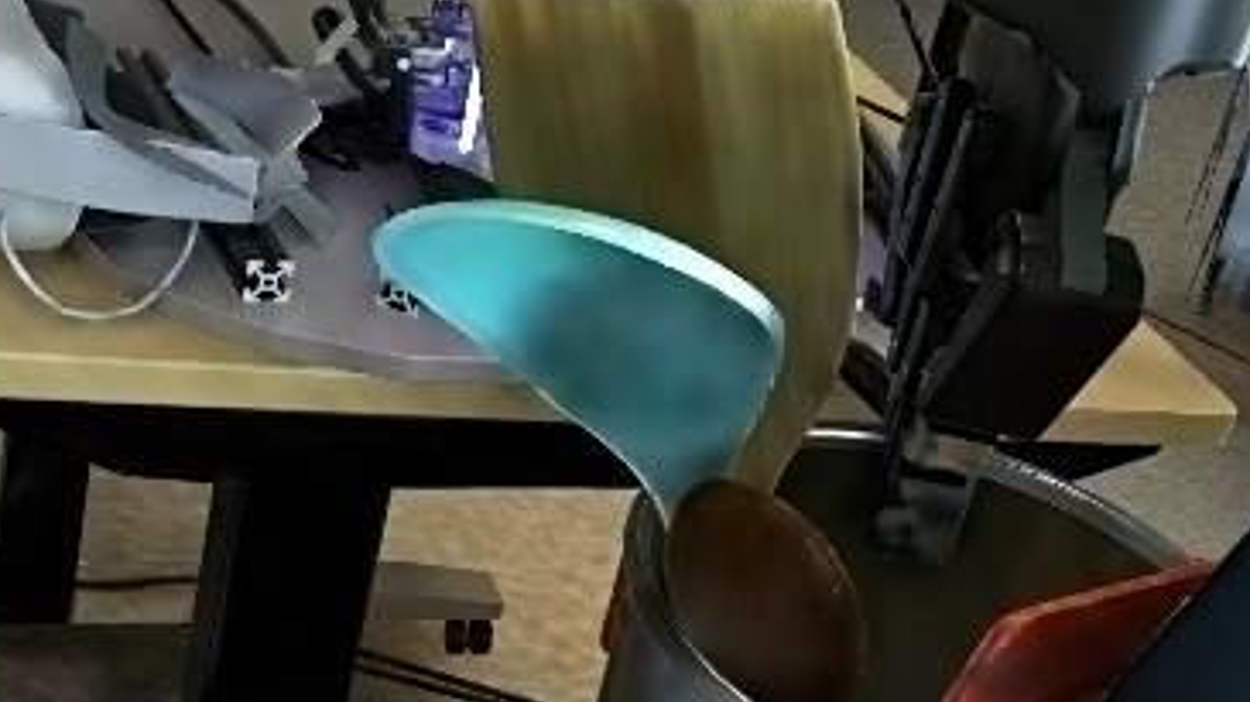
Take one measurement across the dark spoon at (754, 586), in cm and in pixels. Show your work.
True size ≈ 4.6 cm
Edges: (674, 513), (861, 684)
Size in pixels = √((861 - 674)² + (684 - 513)²) = 253 px
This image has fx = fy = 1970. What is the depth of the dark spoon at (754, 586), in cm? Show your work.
Distance = focal length × true size / size in pixels = 1970 × 4.6 / 253 = 35.8 cm
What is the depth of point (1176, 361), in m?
1.128
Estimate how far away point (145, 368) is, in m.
0.827
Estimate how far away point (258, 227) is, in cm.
88.9
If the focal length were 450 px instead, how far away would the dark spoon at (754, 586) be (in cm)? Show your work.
Distance = focal length × true size / size in pixels = 450 × 4.6 / 253 = 8.2 cm
